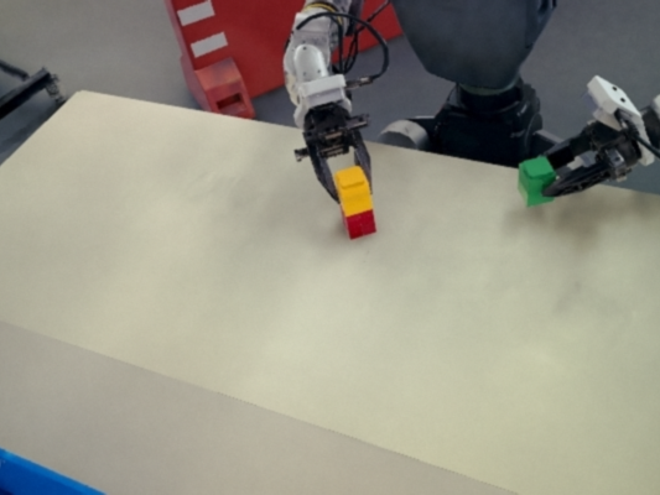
Tell me the distance from the viewpoint to the yellow cube seen at (356, 181).
86.3 centimetres
How far away from the viewer does the red cube seen at (359, 227) sit?
90.6 centimetres
please estimate depth for the green cube seen at (536, 172)
85.2 centimetres
Does the gap between the lens and the point at (119, 129) exceed 200 centimetres?
no
If I'm looking through this camera, how far away is the point at (187, 324)?
87.0 centimetres
What's the camera depth reading for the point at (410, 338)?
81.1 centimetres
What's the z-distance of the point at (58, 285) from the camera?
94.1 centimetres
How far does the point at (229, 253) lie from the point of view of this shot?
93.4 centimetres
